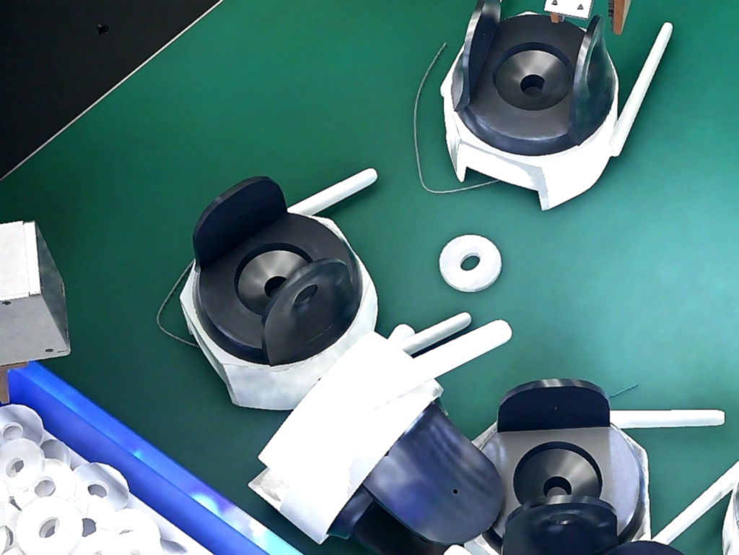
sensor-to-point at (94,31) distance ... 6.9 ft.
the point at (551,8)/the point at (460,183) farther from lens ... The point at (460,183).
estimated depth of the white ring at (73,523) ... 4.7 ft.
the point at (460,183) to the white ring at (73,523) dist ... 1.2 ft.
